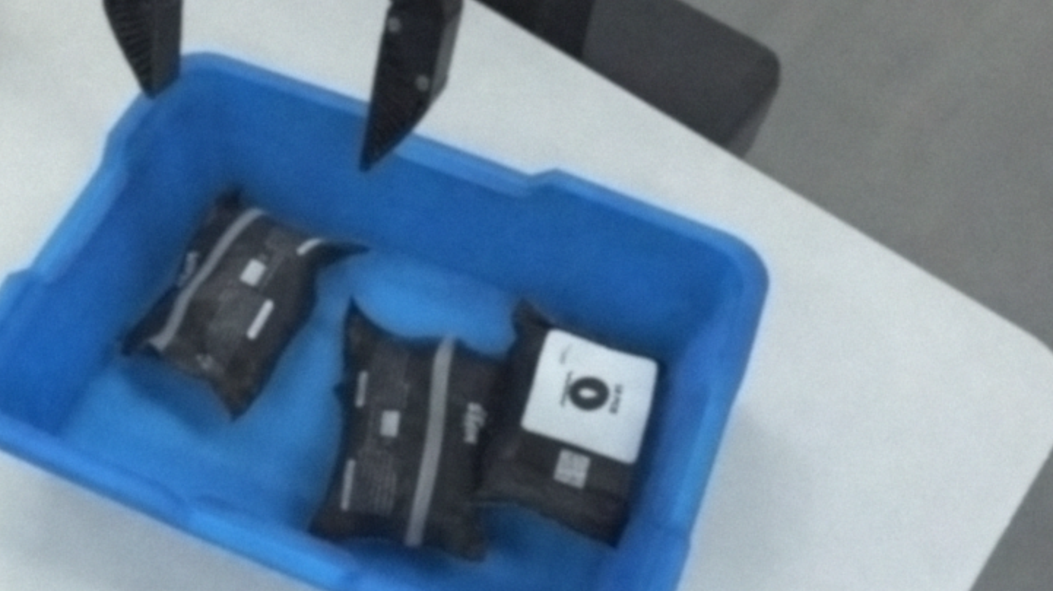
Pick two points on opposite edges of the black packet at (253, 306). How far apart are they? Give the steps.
Physical size ≈ 7.5 cm
Edge pixels: (182, 254), (296, 337)
Apparent size = √((296 - 182)² + (337 - 254)²) = 141 px
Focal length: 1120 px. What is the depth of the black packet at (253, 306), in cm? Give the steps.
Depth = focal length × physical size / apparent size = 1120 × 7.5 / 141 = 59.6 cm
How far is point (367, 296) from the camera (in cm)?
59.9
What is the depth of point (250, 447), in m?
0.555
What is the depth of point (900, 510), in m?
0.553
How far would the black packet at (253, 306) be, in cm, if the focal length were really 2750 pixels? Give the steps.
Depth = focal length × physical size / apparent size = 2750 × 7.5 / 141 = 146.3 cm
